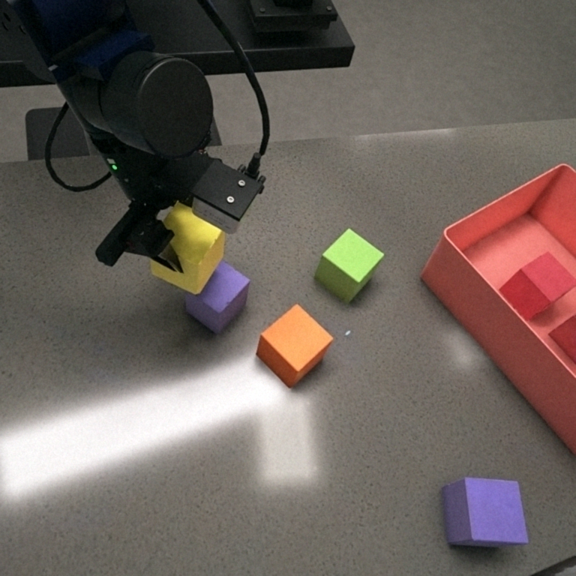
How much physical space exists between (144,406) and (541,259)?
1.700 ft

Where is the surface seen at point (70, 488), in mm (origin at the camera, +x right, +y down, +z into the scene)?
(-212, 195, 495)

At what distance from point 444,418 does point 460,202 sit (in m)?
0.338

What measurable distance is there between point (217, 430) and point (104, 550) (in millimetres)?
151

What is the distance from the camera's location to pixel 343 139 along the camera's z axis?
79.3 cm

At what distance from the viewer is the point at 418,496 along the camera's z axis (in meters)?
0.542

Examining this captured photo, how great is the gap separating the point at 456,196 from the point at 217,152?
36.3cm

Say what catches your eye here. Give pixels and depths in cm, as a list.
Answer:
- red block (529, 291): 64.5 cm
- purple block (463, 502): 49.8 cm
- orange block (299, 337): 55.0 cm
- green block (343, 282): 61.8 cm

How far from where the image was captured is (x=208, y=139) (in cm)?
49.7

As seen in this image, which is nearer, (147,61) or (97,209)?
(147,61)

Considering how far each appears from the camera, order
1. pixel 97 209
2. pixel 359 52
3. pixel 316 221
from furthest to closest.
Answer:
pixel 359 52, pixel 316 221, pixel 97 209

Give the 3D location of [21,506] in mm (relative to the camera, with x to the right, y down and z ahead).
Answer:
(-252, 207, 482)

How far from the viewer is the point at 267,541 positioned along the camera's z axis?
1.637 feet

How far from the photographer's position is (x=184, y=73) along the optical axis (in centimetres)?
32.9

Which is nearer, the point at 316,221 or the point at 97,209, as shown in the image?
the point at 97,209

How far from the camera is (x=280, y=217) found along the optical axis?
69.9cm

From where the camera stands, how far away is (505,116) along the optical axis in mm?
2080

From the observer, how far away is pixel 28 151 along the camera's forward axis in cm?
133.7
